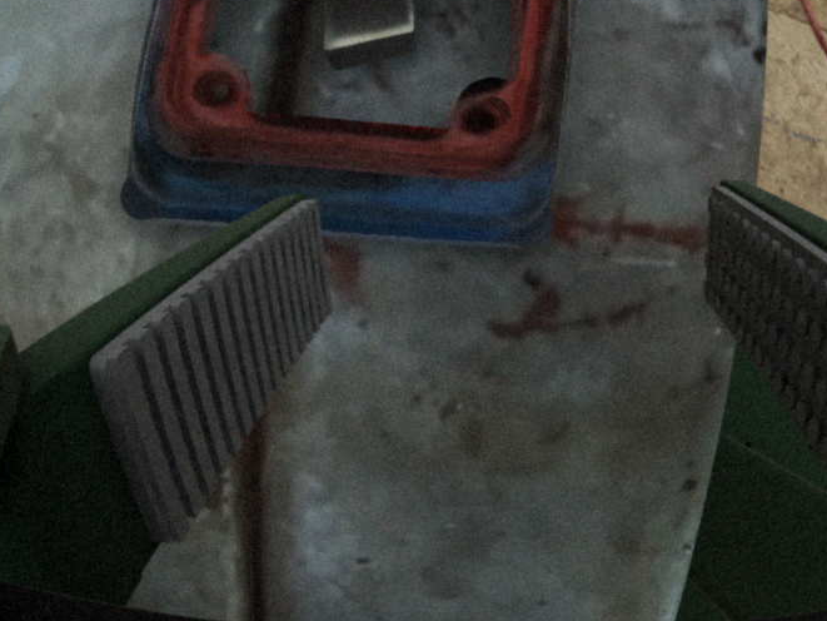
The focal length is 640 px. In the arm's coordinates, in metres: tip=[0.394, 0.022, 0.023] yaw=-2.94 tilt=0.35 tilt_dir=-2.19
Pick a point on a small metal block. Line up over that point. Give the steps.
Small metal block: at (375, 3)
Spot straight below the gripper: (449, 233)
Gap right in the picture ~ -0.021 m
Gap up in the picture ~ 0.074 m
Picture right, in the arm's axes = (cos(yaw), sin(yaw)) = (cos(-2.94), sin(-2.94)) = (-0.980, -0.200)
Picture up, in the arm's axes = (-sin(yaw), cos(yaw)) = (0.200, -0.980)
Move = gap right * picture right + gap up * picture up = -0.021 * (-0.980, -0.200) + 0.074 * (0.200, -0.980) = (0.035, -0.068) m
Goal = tip + move = (0.394, 0.022) + (0.035, -0.068) = (0.429, -0.046) m
Length of the move = sqrt(0.035**2 + (-0.068)**2) = 0.076 m
Lined up before the move (within 0.02 m)? 0.076 >= 0.02, so no
